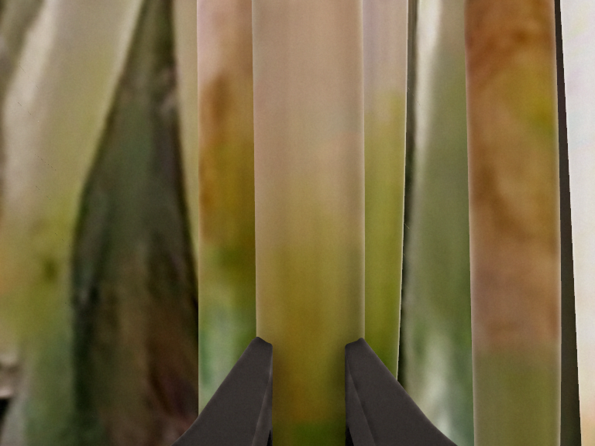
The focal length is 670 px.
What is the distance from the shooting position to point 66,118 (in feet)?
0.550

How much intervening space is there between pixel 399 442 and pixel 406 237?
104 mm

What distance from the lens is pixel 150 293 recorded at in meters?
0.178

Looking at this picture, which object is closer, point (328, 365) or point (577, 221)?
point (328, 365)

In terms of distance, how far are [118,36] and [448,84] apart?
0.280 ft

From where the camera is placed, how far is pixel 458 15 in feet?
0.558

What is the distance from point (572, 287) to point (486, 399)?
43mm

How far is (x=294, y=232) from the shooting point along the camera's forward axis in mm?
101

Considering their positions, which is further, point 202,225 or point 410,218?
point 410,218

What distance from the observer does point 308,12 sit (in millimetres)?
102

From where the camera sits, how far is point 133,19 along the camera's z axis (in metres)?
0.171

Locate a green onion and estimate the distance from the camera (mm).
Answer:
(513, 374), 127 mm

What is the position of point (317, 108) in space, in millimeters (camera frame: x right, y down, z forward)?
(3, -17, 102)

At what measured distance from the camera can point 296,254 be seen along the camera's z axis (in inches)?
3.99

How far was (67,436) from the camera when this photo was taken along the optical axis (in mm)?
180

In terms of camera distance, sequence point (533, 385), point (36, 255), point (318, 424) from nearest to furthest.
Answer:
point (318, 424) → point (533, 385) → point (36, 255)

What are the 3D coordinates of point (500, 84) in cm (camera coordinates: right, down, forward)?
(4.1, -2.8, 13.3)
